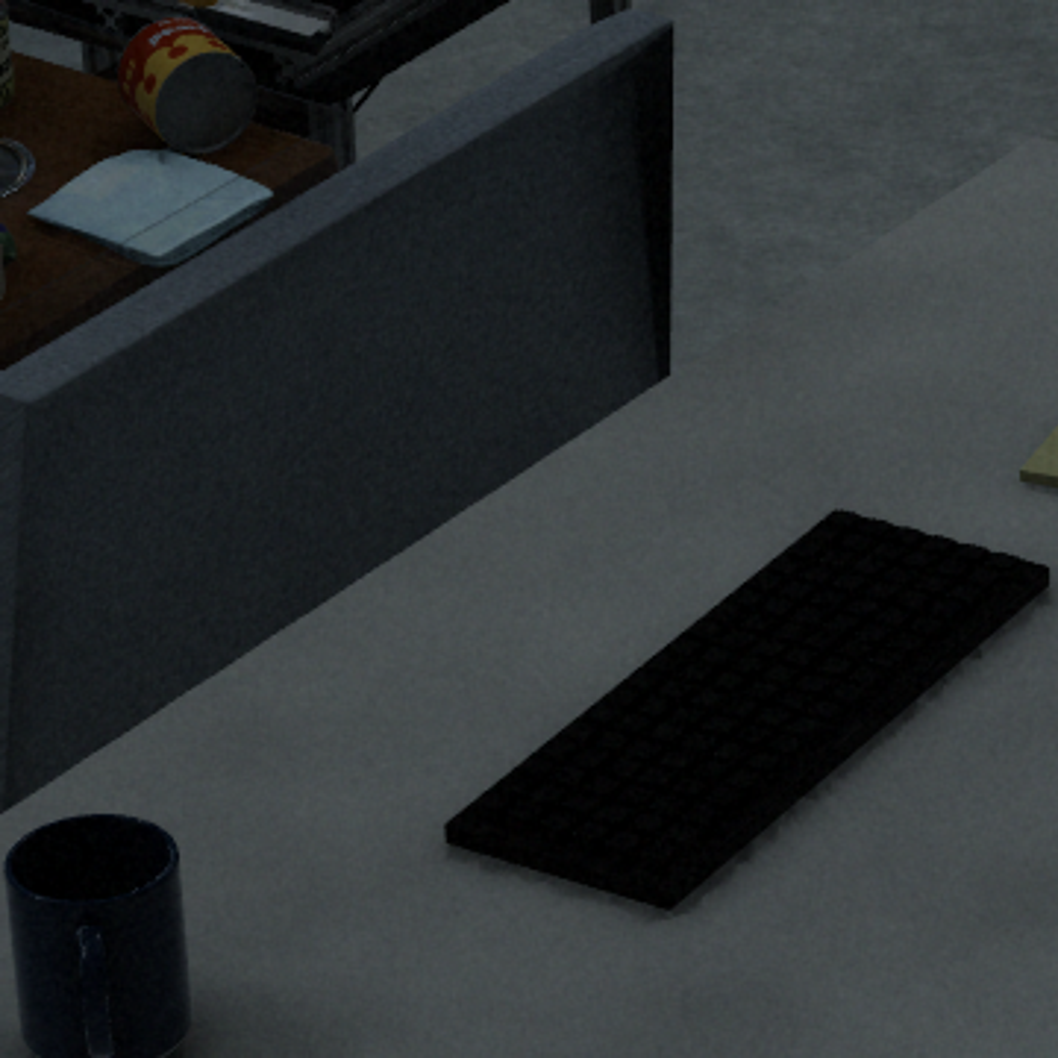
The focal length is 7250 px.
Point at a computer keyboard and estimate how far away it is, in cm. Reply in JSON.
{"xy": [577, 806], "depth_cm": 348.7}
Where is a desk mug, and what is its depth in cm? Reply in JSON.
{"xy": [104, 927], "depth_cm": 328.4}
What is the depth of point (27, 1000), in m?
3.320
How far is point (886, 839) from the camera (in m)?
3.493
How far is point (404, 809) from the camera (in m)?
3.529
